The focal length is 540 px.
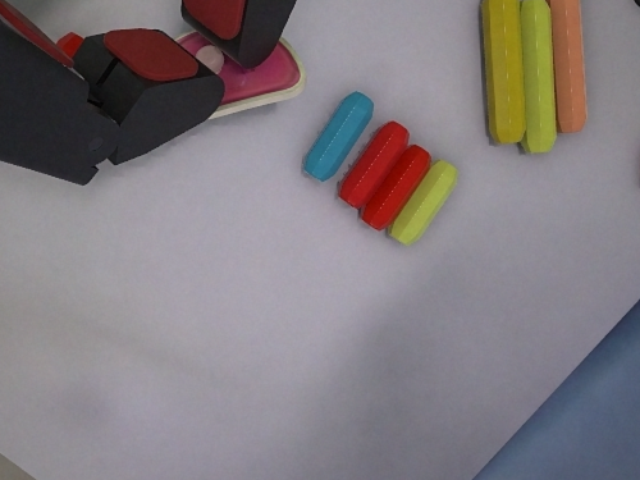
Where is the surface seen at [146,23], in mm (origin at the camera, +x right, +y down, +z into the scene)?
(-91, -114, 269)

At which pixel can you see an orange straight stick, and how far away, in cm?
(575, 100), 31.0 cm

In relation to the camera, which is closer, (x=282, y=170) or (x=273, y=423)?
(x=282, y=170)

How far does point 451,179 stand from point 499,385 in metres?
0.142

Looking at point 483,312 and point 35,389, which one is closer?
point 35,389

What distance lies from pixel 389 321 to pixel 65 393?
0.625 ft

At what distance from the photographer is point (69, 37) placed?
248 millimetres

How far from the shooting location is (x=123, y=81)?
0.191m

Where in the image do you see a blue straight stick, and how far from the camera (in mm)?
[343, 133], 285 mm

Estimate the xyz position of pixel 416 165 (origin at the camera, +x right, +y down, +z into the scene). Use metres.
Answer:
(0.052, -0.041, 0.298)

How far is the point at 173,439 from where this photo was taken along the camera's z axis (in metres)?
0.321

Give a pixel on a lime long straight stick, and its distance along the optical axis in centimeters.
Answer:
(538, 104), 30.6 centimeters

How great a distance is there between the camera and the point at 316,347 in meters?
0.328

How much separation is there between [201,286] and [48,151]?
5.78 inches

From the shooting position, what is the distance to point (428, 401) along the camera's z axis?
351 mm

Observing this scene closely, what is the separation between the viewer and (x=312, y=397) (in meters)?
0.334

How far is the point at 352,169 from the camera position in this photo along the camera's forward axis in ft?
0.973

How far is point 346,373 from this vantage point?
0.335 meters

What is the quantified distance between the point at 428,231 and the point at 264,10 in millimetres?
169

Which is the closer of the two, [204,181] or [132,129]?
[132,129]
